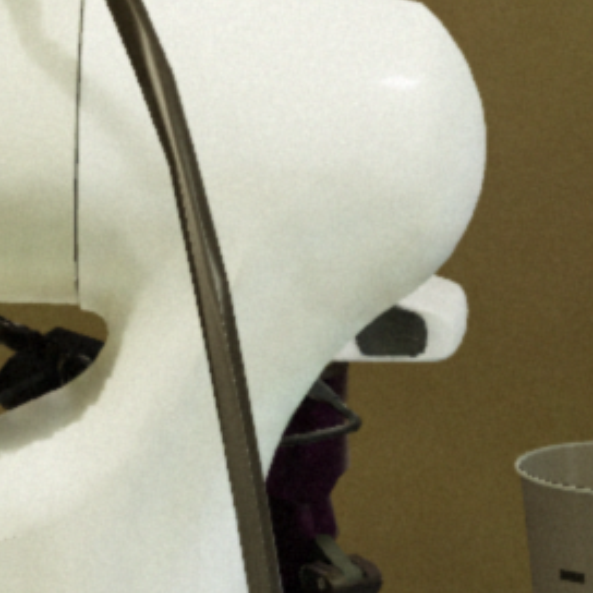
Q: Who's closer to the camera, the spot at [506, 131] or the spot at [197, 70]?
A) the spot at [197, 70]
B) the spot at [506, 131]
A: A) the spot at [197, 70]
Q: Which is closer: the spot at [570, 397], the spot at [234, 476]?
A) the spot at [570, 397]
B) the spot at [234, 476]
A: B) the spot at [234, 476]
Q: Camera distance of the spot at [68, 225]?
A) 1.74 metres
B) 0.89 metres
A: A) 1.74 metres
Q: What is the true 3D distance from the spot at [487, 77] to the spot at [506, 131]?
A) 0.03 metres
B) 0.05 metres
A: A) 0.03 metres
